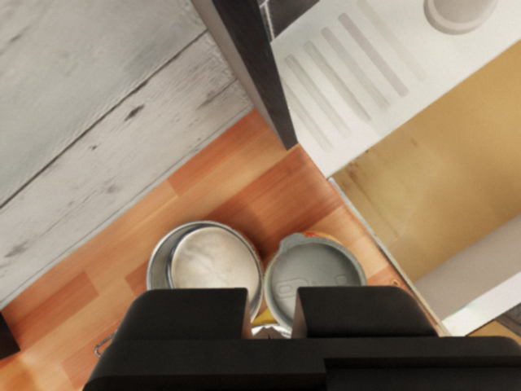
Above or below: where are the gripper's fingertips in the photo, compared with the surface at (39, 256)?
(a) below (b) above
(a)

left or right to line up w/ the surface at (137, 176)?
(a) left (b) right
(a)

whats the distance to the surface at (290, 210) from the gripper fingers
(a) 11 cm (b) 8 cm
(a)

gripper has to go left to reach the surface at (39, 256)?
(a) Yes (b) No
(a)

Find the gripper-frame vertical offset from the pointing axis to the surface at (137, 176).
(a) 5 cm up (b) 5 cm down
(a)

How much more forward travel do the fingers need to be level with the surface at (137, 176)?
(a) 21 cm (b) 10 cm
(b)

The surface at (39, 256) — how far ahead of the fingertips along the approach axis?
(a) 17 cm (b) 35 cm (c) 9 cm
(c)

